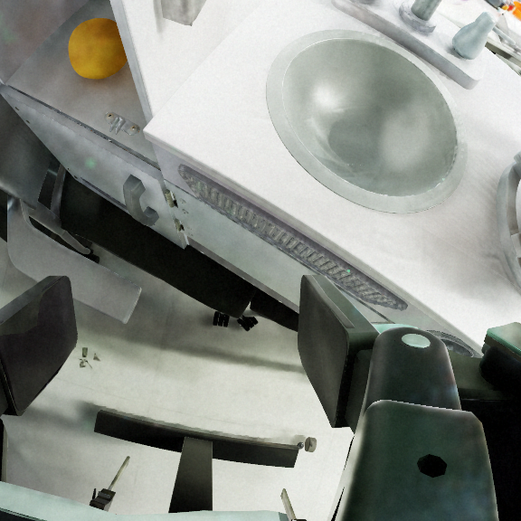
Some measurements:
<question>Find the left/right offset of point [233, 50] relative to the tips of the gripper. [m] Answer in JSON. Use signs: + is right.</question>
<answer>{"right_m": 0.022}</answer>
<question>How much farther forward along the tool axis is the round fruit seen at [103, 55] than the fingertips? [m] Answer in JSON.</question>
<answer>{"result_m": 0.223}</answer>
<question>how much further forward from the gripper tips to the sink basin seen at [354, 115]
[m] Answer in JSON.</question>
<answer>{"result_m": 0.208}</answer>
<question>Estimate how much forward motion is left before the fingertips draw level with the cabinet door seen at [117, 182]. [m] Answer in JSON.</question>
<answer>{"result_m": 0.332}</answer>
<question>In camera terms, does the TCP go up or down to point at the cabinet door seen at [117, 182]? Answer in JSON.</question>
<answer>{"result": "up"}</answer>
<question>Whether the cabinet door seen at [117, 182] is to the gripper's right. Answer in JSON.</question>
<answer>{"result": false}</answer>
